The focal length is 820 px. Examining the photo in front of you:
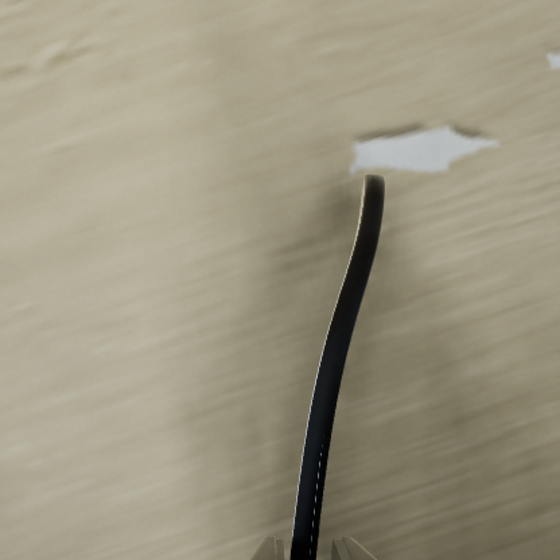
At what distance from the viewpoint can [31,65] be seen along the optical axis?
0.510 feet

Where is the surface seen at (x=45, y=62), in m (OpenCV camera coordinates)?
(-0.045, -0.042, 0.155)

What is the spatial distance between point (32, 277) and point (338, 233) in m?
0.059

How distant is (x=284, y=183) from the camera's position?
156mm

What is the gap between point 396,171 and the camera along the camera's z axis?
157mm

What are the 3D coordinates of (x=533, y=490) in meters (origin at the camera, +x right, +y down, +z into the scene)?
(0.048, 0.040, 0.156)

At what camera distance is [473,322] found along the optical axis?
15.7 cm

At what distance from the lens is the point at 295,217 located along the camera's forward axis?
0.156 metres

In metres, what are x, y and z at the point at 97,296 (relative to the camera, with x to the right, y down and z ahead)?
(-0.035, 0.003, 0.155)

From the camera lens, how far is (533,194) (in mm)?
157

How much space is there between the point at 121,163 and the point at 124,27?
0.026 meters

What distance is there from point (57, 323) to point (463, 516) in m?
0.086

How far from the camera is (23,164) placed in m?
0.155

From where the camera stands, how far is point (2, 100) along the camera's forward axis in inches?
6.11

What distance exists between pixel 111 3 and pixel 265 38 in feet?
0.100

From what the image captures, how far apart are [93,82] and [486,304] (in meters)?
0.086

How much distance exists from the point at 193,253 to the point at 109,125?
29 millimetres

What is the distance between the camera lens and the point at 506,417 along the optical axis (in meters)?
0.156
